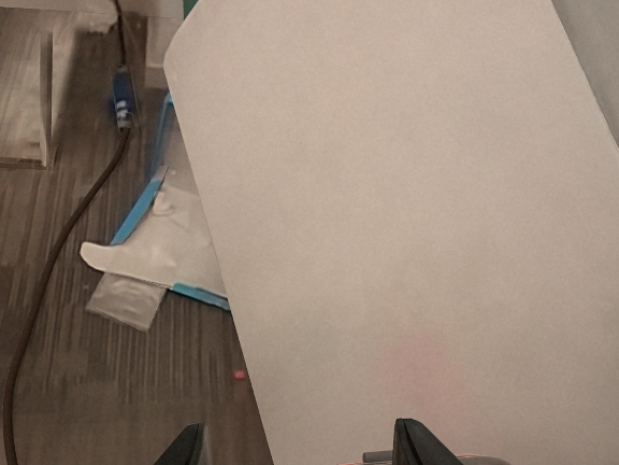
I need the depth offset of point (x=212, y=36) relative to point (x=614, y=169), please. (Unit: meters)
Approx. 0.478 metres
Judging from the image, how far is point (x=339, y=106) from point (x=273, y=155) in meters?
Approx. 0.158 metres
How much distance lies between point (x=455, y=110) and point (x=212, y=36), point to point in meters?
Approx. 0.554 metres
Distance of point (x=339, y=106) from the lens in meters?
Approx. 0.841 metres
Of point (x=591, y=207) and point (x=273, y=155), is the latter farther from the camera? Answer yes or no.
Yes
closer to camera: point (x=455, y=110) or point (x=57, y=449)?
Point (x=455, y=110)
